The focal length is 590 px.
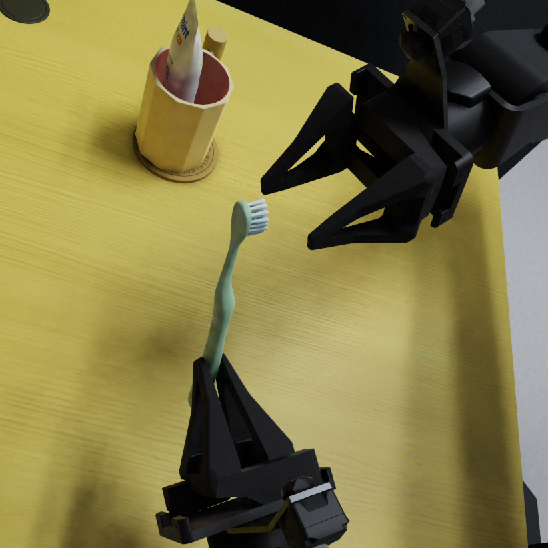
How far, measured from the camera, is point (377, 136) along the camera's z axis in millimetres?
376

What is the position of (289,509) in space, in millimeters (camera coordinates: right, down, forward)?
(8, 114, 280)

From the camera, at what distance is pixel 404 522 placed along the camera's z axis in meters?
0.56

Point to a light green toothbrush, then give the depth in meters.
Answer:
(242, 213), 0.286 meters

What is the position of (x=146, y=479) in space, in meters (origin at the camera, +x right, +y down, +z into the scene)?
(-0.109, 0.175, 0.493)

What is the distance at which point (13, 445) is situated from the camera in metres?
0.47

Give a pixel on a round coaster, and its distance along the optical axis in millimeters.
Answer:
[210,165], 671 millimeters

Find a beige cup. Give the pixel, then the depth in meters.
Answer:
(178, 144), 0.609 meters

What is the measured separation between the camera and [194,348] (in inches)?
22.25

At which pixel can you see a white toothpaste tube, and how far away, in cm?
(181, 44), 53.6 cm

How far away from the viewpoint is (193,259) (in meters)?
0.61

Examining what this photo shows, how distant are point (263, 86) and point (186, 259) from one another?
0.949 feet

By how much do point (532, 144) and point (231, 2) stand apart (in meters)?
0.72

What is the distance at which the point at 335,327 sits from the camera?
0.63m

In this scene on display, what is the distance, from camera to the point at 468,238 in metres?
0.77

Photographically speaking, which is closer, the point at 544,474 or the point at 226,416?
the point at 226,416

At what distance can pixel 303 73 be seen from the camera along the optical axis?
31.86 inches

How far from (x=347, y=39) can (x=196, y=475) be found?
0.93 meters

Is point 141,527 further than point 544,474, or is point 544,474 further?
point 544,474

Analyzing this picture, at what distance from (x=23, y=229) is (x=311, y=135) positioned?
32.6cm

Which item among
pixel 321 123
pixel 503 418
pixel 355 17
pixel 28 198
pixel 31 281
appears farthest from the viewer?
pixel 355 17
